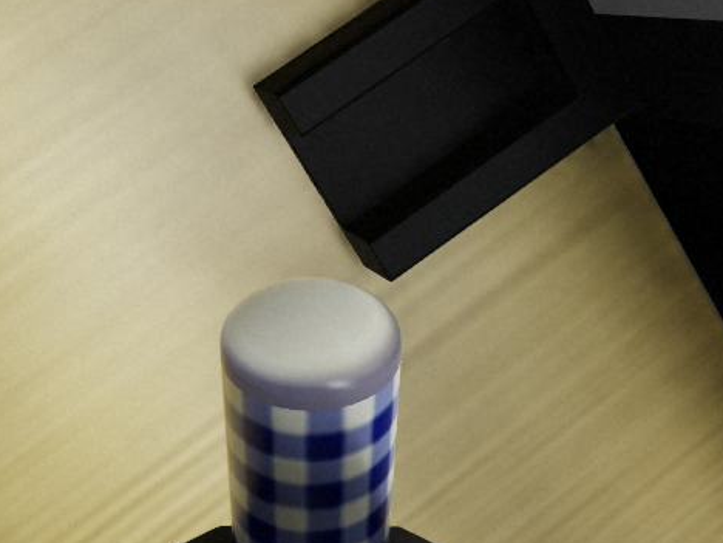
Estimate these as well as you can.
1. Give me the depth of the spoon near (312, 338). I need it in centimetres. Return JSON.
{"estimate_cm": 11.5}
2. What depth does the camera see point (572, 345) at? I need it in centimetres. Return JSON.
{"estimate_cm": 37.5}
3. Where along the depth axis is point (266, 534), counting from the camera? I need it in centimetres. Return JSON.
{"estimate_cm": 12.4}
4. What is the distance between the camera and point (285, 389)? I need it in centimetres. Return JSON.
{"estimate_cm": 11.4}
5. Give me the range from the camera to point (320, 447). I need it in centimetres. Return JSON.
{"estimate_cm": 11.7}
6. Guess how far point (139, 310) is from the lens. I need it in centimetres. Return JSON.
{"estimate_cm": 33.5}
7. What's the straight distance from the spoon near (312, 338) over to point (320, 447)? I need it in centimetres. Return JSON.
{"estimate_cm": 0.9}
